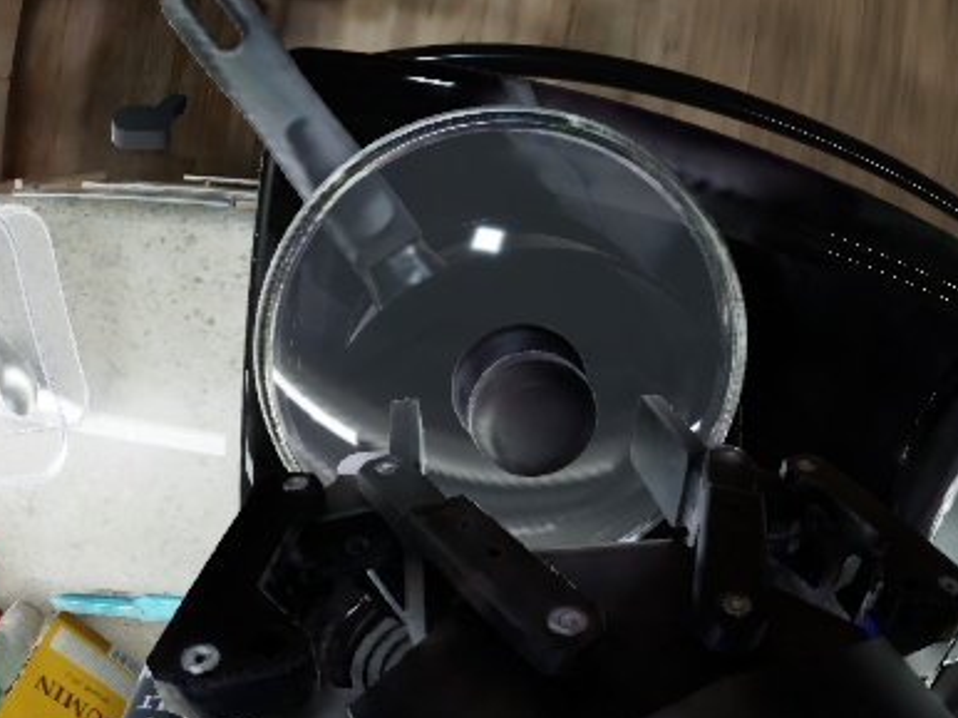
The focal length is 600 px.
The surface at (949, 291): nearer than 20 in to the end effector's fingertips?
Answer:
yes
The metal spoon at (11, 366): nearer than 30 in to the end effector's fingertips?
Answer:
yes
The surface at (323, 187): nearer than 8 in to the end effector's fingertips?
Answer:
yes
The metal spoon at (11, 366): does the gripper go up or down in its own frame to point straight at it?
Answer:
down
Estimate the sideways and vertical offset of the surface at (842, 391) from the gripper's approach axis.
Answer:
right by 10.1 in, down by 2.1 in
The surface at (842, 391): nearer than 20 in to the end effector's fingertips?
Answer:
yes
